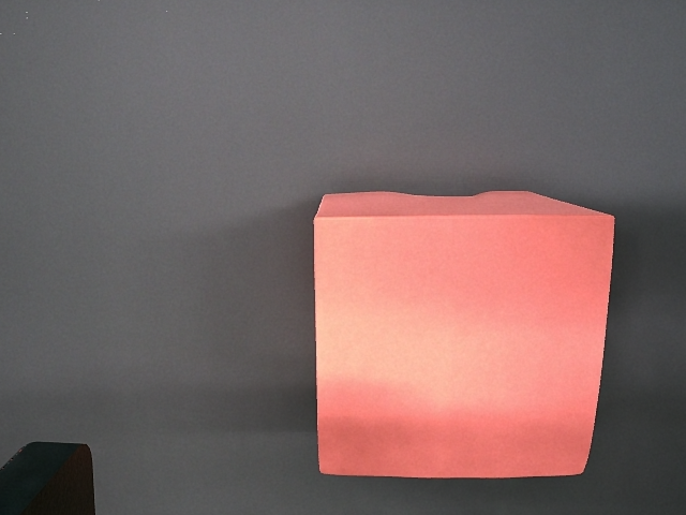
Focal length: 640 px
Would you say the coral block near <463, 305> is behind the spot at pixel <265, 33>, depth-wise, from the camera's view?
No.
If I'm looking through this camera, how far away is the spot at pixel <118, 381> (centimeters)? Answer in a sentence.
The distance from the camera to the spot at pixel <118, 381> is 20.4 cm.
Say the depth of the spot at pixel <316, 445>. I need it in centimeters. Answer in a sentence.
The distance from the camera to the spot at pixel <316, 445> comes out to 20.7 cm.
how about the spot at pixel <183, 49>, is it farther than 40 cm from the camera
No.
How far off is the spot at pixel <20, 340> from whoever took this picture (centimeters)? Answer in a sentence.
The distance between the lens and the spot at pixel <20, 340> is 20.2 cm.
Estimate, in the real 3D scene, the distance from the spot at pixel <183, 49> to the coral block near <463, 305>. I need it in centimeters. Answer in a sentence.
The direct distance between the spot at pixel <183, 49> and the coral block near <463, 305> works out to 11.1 cm.
